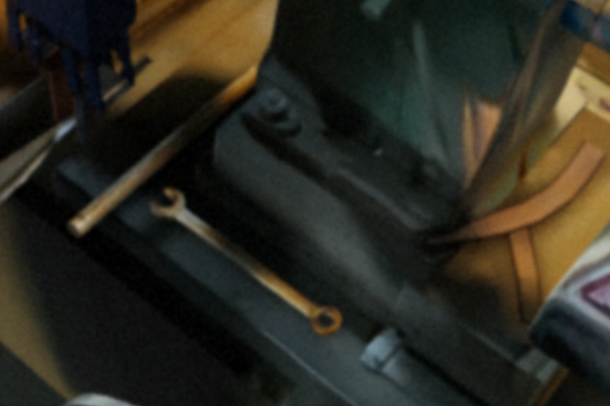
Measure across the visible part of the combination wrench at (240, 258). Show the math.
Real span: about 14.3 cm
Endpoints: (170, 206), (336, 330)
Apparent span = sqrt((336 - 170)^2 + (330 - 206)^2) = 207 px
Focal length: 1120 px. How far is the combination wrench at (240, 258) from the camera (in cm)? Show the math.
Depth = focal length * real span / apparent span = 1120 * 14.3 / 207 = 77.4 cm
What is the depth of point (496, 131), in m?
0.66
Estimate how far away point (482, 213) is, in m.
0.72
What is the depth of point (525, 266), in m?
0.69
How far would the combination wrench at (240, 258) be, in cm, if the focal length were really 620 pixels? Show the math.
Depth = focal length * real span / apparent span = 620 * 14.3 / 207 = 42.8 cm
